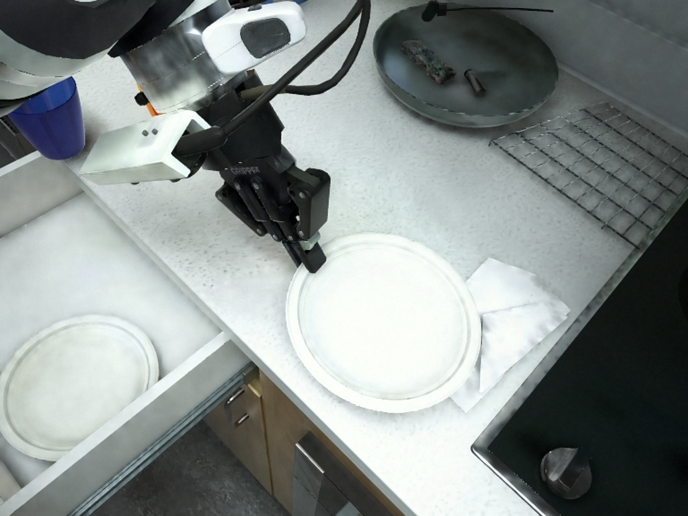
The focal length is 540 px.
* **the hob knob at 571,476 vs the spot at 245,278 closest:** the hob knob at 571,476
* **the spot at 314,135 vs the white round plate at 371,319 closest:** the white round plate at 371,319
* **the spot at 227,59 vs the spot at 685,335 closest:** the spot at 227,59
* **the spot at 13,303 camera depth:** 696 mm
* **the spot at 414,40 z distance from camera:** 783 mm
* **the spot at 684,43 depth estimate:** 690 mm
